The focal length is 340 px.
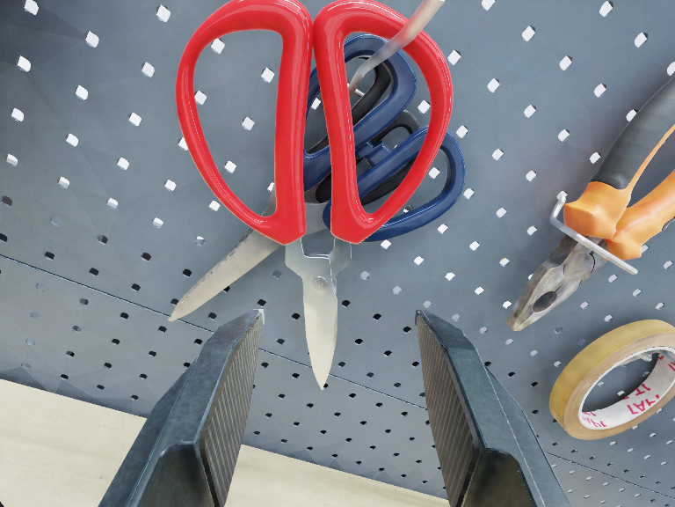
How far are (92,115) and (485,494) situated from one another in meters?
0.215

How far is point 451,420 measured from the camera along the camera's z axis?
7.7 cm

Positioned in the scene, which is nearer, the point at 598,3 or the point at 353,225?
the point at 353,225

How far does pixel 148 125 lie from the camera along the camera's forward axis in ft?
0.565

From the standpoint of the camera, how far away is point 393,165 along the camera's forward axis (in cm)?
15.3

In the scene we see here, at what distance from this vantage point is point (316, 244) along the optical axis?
20.8cm

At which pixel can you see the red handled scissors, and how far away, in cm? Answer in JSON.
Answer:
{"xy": [309, 268], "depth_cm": 14.7}

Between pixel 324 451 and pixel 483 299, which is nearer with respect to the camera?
pixel 483 299

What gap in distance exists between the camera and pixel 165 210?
0.635 ft

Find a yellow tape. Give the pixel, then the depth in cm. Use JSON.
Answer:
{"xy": [663, 383], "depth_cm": 26.2}

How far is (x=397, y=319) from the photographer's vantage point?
237 mm

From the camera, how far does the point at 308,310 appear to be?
0.522 feet

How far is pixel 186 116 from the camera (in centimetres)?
11.5

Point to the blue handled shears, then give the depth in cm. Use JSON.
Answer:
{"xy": [372, 123], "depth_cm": 14.5}

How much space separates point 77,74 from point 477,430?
0.212 m

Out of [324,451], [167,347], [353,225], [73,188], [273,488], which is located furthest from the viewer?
[324,451]

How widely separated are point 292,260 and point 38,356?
22.3cm

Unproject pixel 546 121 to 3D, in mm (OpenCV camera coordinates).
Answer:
(110, -70, 180)

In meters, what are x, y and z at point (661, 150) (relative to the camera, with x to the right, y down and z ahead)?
(0.180, -0.057, 0.190)

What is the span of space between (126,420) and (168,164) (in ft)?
0.661
